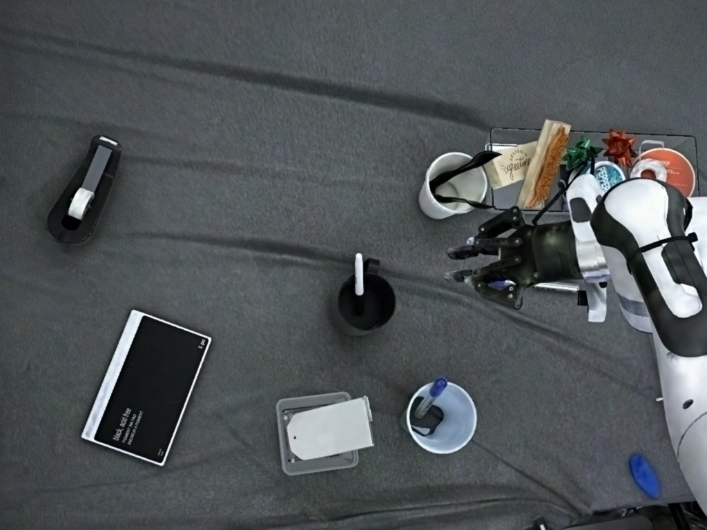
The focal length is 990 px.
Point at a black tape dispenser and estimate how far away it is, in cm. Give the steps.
Position in the image: (97, 171)
Edges: (63, 242), (114, 140)
Apparent span = sqrt((114 - 63)**2 + (242 - 140)**2) = 114 px
Physical span ~ 16.0 cm
Depth = focal length * physical span / apparent span = 990 * 16.0 / 114 = 138.9 cm
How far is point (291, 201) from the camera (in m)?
1.485
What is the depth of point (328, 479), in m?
1.430
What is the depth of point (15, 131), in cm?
143.7
